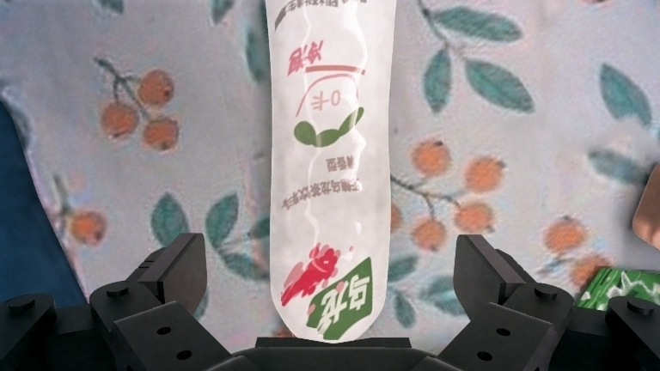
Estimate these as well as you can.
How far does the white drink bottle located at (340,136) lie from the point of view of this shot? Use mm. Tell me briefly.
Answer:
184 millimetres, roughly.
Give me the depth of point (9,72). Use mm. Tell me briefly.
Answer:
Close to 234 millimetres.
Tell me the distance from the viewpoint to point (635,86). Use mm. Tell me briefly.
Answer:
Roughly 234 millimetres from the viewpoint.
